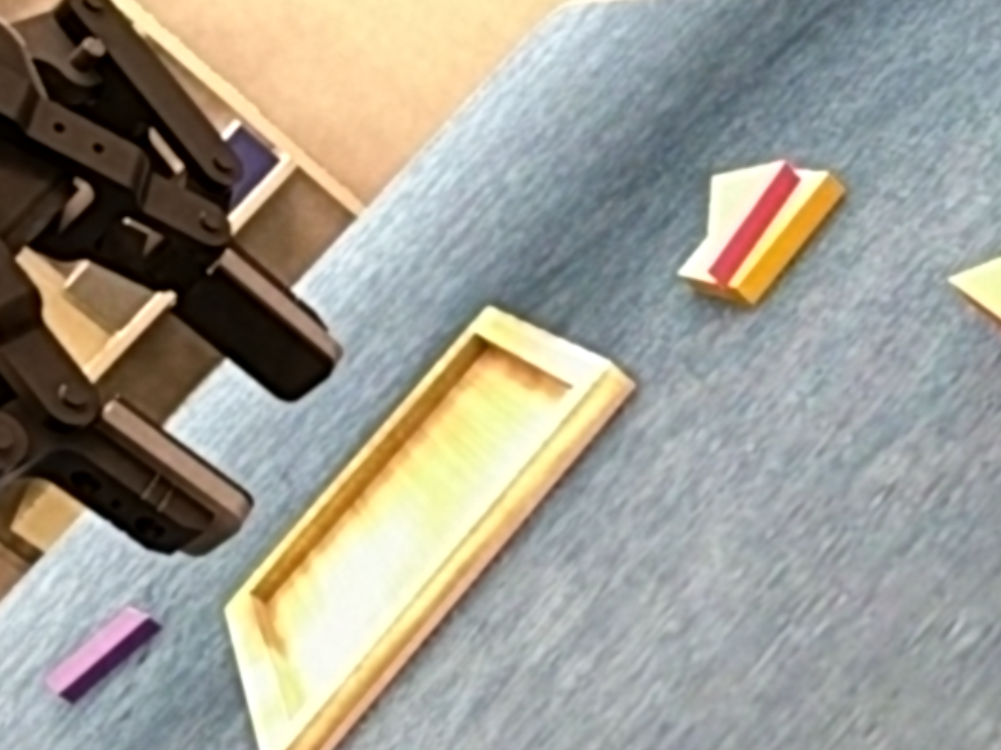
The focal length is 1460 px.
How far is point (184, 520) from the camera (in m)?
0.303
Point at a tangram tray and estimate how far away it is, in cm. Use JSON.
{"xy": [330, 577], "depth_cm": 39.4}
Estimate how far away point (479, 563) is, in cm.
32.9
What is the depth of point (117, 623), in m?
0.513
